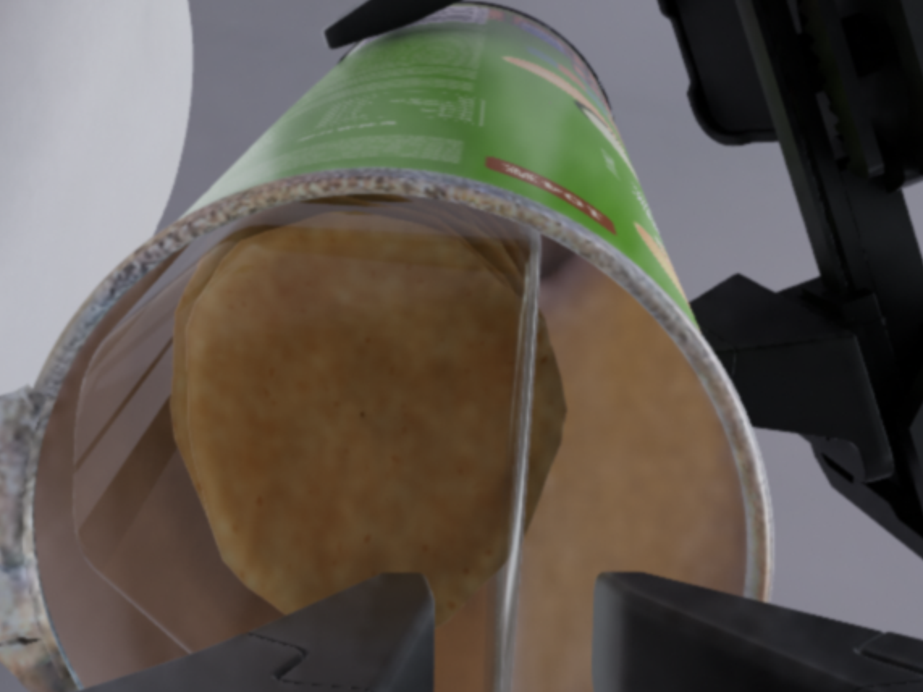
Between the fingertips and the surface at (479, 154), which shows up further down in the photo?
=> The fingertips.
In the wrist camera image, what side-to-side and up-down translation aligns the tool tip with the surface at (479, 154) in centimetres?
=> 0.1 centimeters left, 3.5 centimeters up.
